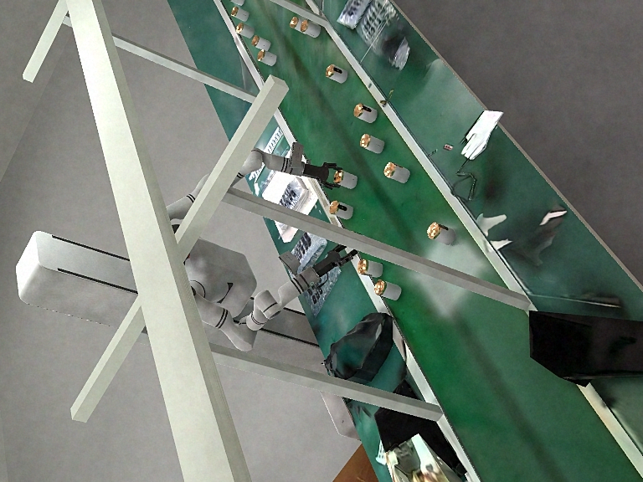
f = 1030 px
1. How far is the canister at pixel (346, 177) from where the picture was taken?
From the lens, the canister at pixel (346, 177) is about 3.85 m away.
2. I'd like to know how much farther pixel (311, 13) is than the black bag at pixel (371, 345) from where the camera is.
The distance from the camera to pixel (311, 13) minus the distance to the black bag at pixel (371, 345) comes out to 1.00 m.
3. Checking: how far is pixel (303, 259) from my camera right now?
In this image, the depth of pixel (303, 259) is roughly 3.94 m.
4. How far away does pixel (69, 273) sit from the point where this was shot?
The depth of pixel (69, 273) is 3.39 m.
5. How far into the scene is pixel (150, 318), counting from the camera?
The distance between the lens and pixel (150, 318) is 2.34 m.
6. From this vantage point, how far off is pixel (201, 224)?
The camera sees pixel (201, 224) at a depth of 2.43 m.
7. Tell me how far into the scene pixel (414, 240) sits, measured from the camera.
Pixel (414, 240) has a depth from the camera of 3.47 m.
